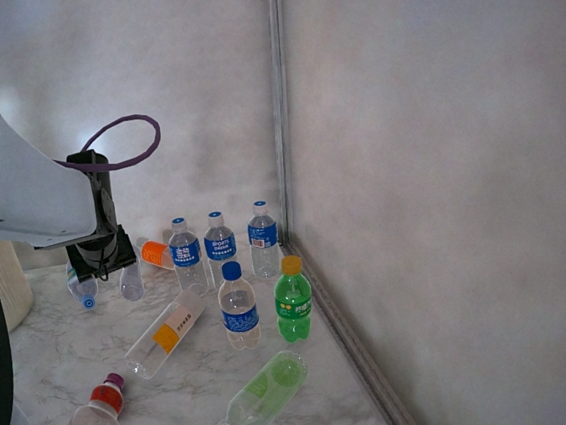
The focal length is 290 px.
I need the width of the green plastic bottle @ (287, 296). roughly 5.8 centimetres
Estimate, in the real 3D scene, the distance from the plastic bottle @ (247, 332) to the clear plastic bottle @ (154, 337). roughly 15.6 centimetres
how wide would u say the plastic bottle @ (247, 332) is roughly 5.4 centimetres
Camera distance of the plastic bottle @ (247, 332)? roughly 43.5 centimetres
